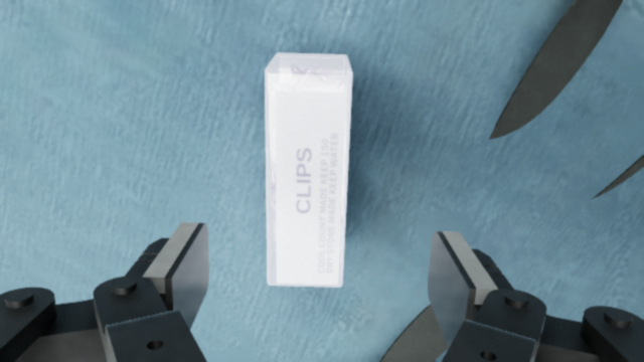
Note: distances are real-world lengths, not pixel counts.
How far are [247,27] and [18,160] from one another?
12.3cm

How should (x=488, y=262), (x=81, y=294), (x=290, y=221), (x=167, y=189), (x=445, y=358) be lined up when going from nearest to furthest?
(x=445, y=358) → (x=488, y=262) → (x=290, y=221) → (x=167, y=189) → (x=81, y=294)

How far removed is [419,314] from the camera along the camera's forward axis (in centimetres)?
26.9

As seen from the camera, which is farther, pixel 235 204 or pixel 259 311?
pixel 259 311

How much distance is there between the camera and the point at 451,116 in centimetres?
23.3

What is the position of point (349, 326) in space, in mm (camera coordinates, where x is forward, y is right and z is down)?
(272, 14, 76)

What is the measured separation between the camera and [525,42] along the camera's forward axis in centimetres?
22.1

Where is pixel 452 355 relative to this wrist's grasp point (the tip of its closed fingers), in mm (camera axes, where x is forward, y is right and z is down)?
(-72, 21, 5)

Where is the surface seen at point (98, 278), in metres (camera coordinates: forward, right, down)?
(0.263, -0.112, 0.049)

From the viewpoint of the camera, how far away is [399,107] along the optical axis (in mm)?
231

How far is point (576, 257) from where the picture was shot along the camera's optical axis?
0.844 ft

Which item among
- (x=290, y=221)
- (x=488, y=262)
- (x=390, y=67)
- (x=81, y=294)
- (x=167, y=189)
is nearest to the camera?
(x=488, y=262)

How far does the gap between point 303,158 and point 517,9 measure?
0.11 metres

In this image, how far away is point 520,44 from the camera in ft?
0.73

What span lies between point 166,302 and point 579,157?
0.651ft

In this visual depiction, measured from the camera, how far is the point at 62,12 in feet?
0.71

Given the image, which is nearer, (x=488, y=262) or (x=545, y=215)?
(x=488, y=262)

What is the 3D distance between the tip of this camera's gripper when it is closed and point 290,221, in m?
0.05

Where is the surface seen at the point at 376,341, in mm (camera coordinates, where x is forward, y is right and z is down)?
(275, 29, 85)

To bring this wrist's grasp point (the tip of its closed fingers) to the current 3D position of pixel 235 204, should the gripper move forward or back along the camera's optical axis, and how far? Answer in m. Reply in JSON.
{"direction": "forward", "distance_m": 0.093}

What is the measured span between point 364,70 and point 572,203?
0.12m

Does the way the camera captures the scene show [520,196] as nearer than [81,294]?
Yes

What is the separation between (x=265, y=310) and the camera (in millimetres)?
269

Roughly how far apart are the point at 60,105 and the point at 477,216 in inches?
7.77

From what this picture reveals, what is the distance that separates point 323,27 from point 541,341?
6.14 inches

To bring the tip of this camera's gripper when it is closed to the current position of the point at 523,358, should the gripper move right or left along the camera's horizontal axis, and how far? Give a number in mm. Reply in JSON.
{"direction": "right", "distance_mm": 33}

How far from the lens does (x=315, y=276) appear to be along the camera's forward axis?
0.691ft
